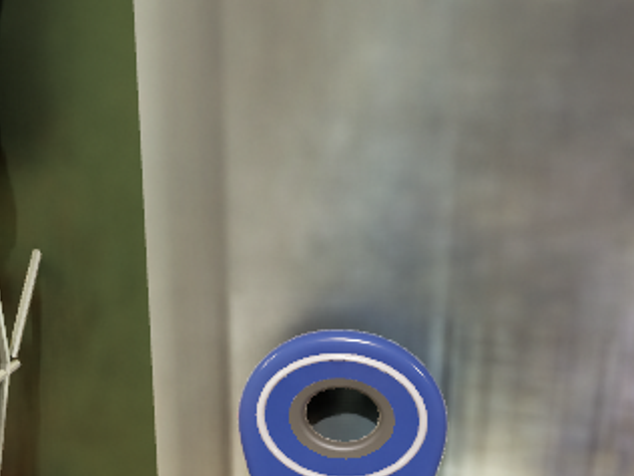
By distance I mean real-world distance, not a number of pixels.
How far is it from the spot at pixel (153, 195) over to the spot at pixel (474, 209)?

5.2 centimeters

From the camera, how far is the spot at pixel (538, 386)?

18.5 centimeters

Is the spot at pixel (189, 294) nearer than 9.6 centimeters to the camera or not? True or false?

false

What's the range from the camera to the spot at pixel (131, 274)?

19.6 centimeters

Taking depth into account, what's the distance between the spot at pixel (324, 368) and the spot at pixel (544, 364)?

3.5 centimeters

